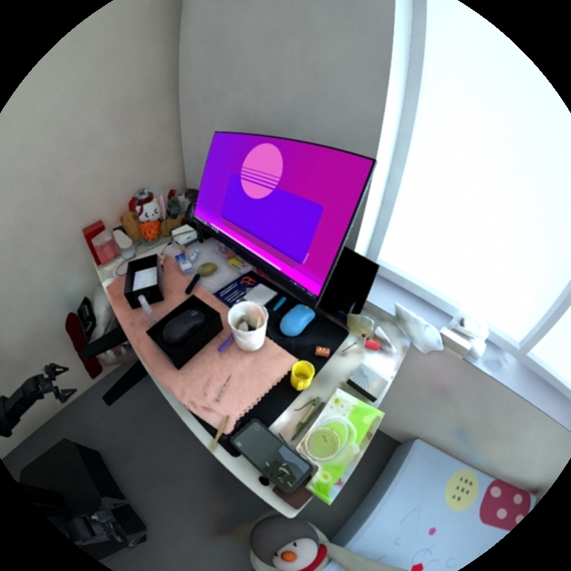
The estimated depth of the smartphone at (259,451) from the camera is 14.4 in.
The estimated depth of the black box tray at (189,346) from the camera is 19.6 in.
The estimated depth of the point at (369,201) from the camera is 20.8 in.
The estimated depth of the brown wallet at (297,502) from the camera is 11.5 in.
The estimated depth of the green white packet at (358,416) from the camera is 16.3 in.
